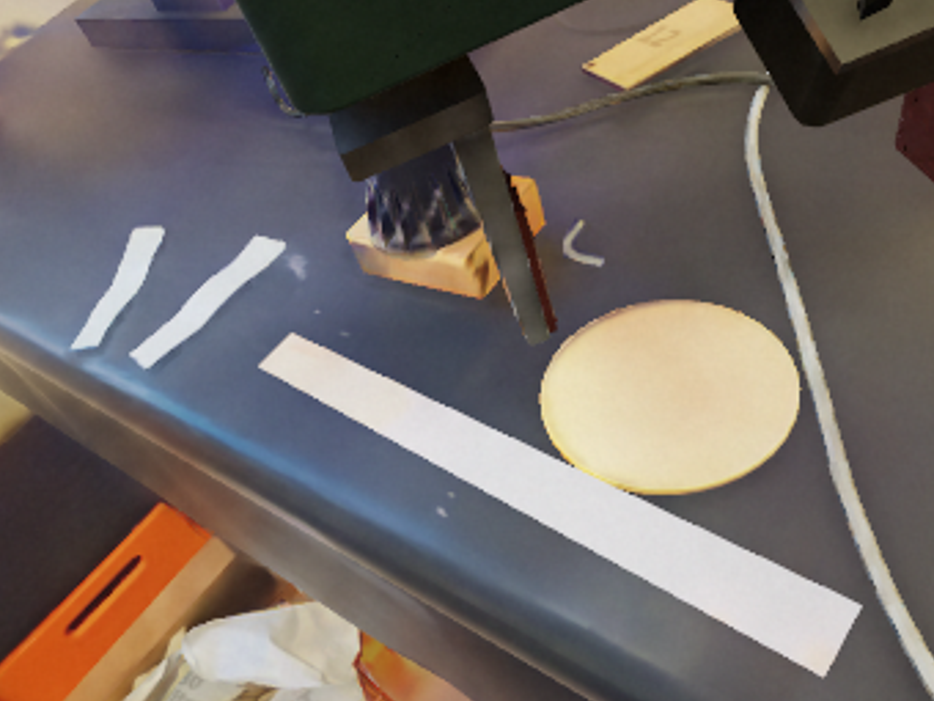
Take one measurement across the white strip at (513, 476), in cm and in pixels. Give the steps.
Physical span: about 20.4 cm
Edge pixels: (269, 354), (843, 641)
Apparent span = sqrt((843 - 269)^2 + (641 - 354)^2) = 642 px
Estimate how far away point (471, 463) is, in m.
0.229
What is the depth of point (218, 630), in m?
0.686
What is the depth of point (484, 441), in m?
0.232
